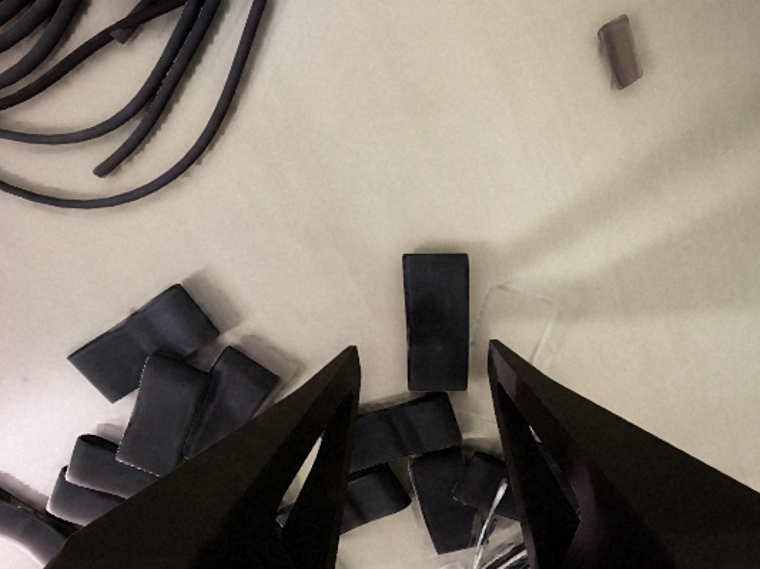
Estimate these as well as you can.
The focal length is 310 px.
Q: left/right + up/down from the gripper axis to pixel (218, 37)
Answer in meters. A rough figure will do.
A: 0.07 meters to the left / 0.10 meters up
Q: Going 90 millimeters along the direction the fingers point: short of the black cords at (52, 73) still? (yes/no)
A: no
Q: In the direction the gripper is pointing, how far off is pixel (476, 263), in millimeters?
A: approximately 23 millimeters
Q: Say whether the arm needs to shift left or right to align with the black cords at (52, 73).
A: left
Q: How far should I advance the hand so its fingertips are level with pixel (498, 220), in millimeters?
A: approximately 27 millimeters
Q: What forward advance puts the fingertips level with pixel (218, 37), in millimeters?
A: approximately 43 millimeters
